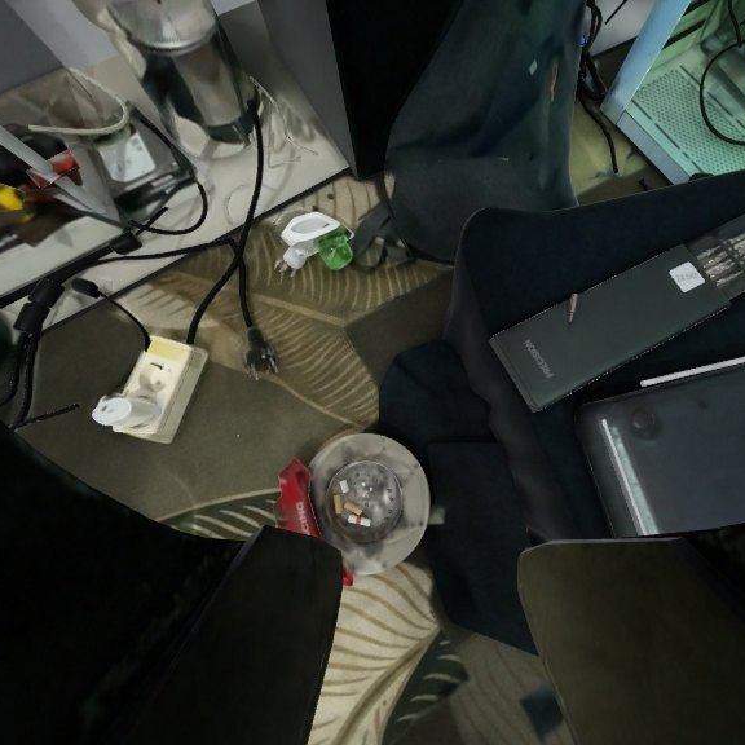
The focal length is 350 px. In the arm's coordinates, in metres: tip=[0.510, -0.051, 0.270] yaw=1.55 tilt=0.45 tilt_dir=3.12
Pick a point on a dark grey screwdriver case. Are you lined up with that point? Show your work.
Dark grey screwdriver case: pixel (679, 277)
Going straight down, the gripper lands at: (411, 470)
Gap right in the picture ~ 0.188 m
Gap up in the picture ~ 0.142 m
Picture right, in the arm's axes = (cos(yaw), sin(yaw)) = (cos(1.55), sin(1.55)) = (0.021, 1.000)
Picture up, in the arm's axes = (-sin(yaw), cos(yaw)) = (-1.000, 0.021)
Move = gap right * picture right + gap up * picture up = 0.188 * (0.021, 1.000) + 0.142 * (-1.000, 0.021) = (-0.138, 0.191) m
New position = tip + move = (0.510, -0.051) + (-0.138, 0.191) = (0.372, 0.140) m
Length of the move = sqrt((-0.138)**2 + 0.191**2) = 0.236 m
Lined up (within 0.02 m)? 0.236 >= 0.02, so no
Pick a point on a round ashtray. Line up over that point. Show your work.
Round ashtray: pixel (362, 549)
Going straight down, the gripper lands at: (411, 470)
Gap right in the picture ~ -0.050 m
Gap up in the picture ~ -0.077 m
Picture right, in the arm's axes = (cos(yaw), sin(yaw)) = (cos(1.55), sin(1.55)) = (0.021, 1.000)
Picture up, in the arm's axes = (-sin(yaw), cos(yaw)) = (-1.000, 0.021)
Move = gap right * picture right + gap up * picture up = -0.050 * (0.021, 1.000) + (-0.077) * (-1.000, 0.021) = (0.076, -0.052) m
New position = tip + move = (0.510, -0.051) + (0.076, -0.052) = (0.586, -0.103) m
Length of the move = sqrt(0.076**2 + (-0.052)**2) = 0.092 m
Already lined up (within 0.02 m)? 0.092 >= 0.02, so no
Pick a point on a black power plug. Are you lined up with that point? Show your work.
Black power plug: pixel (261, 355)
Going straight down, the gripper lands at: (411, 470)
Gap right in the picture ~ -0.178 m
Gap up in the picture ~ 0.133 m
Picture right, in the arm's axes = (cos(yaw), sin(yaw)) = (cos(1.55), sin(1.55)) = (0.021, 1.000)
Picture up, in the arm's axes = (-sin(yaw), cos(yaw)) = (-1.000, 0.021)
Move = gap right * picture right + gap up * picture up = -0.178 * (0.021, 1.000) + 0.133 * (-1.000, 0.021) = (-0.137, -0.175) m
New position = tip + move = (0.510, -0.051) + (-0.137, -0.175) = (0.373, -0.226) m
Length of the move = sqrt((-0.137)**2 + (-0.175)**2) = 0.222 m
Lined up (within 0.02 m)? 0.222 >= 0.02, so no
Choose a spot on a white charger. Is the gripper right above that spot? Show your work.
White charger: pixel (132, 414)
Going straight down, the gripper lands at: (411, 470)
Gap right in the picture ~ -0.291 m
Gap up in the picture ~ 0.059 m
Picture right, in the arm's axes = (cos(yaw), sin(yaw)) = (cos(1.55), sin(1.55)) = (0.021, 1.000)
Picture up, in the arm's axes = (-sin(yaw), cos(yaw)) = (-1.000, 0.021)
Move = gap right * picture right + gap up * picture up = -0.291 * (0.021, 1.000) + 0.059 * (-1.000, 0.021) = (-0.065, -0.290) m
New position = tip + move = (0.510, -0.051) + (-0.065, -0.290) = (0.445, -0.341) m
Length of the move = sqrt((-0.065)**2 + (-0.290)**2) = 0.297 m
Lined up (within 0.02 m)? 0.297 >= 0.02, so no
